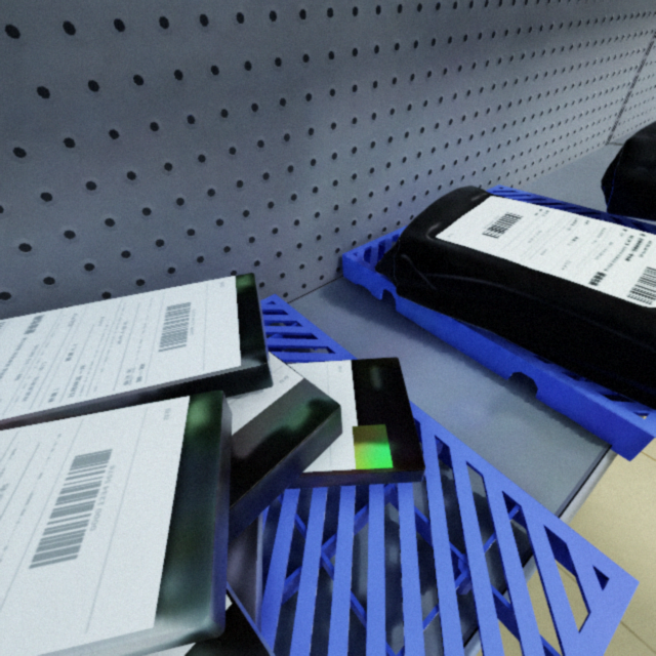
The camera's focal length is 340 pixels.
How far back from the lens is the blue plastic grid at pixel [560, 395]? In this image, the depth of the blue plastic grid at pixel [560, 395] is roughly 24.4 cm.
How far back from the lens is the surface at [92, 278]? In this image, the depth of the surface at [92, 278] is roughly 24.8 cm.
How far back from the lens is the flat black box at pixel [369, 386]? In this image, the depth of the flat black box at pixel [369, 386] is roughly 20.5 cm.
